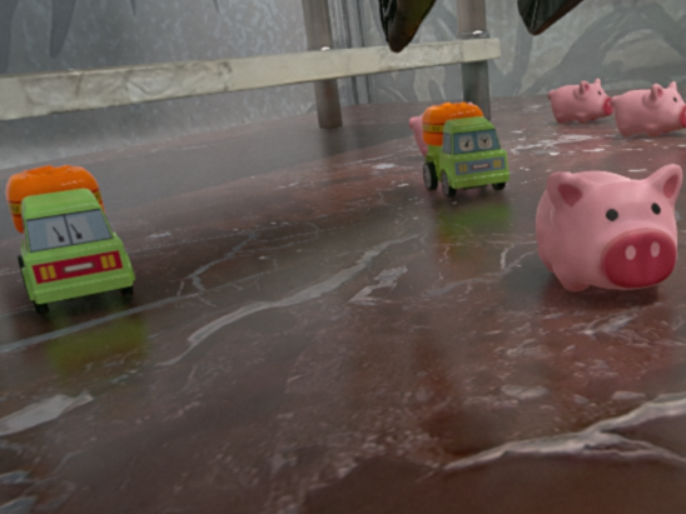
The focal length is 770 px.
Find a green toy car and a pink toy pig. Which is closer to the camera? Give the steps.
Green toy car: at (460, 128), depth ≈ 32.9 cm
Pink toy pig: at (666, 109), depth ≈ 46.2 cm
Comparison: 32.9 < 46.2
Answer: green toy car
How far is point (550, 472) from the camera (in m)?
0.12
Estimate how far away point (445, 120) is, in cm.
33.9
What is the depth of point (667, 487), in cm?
11.1
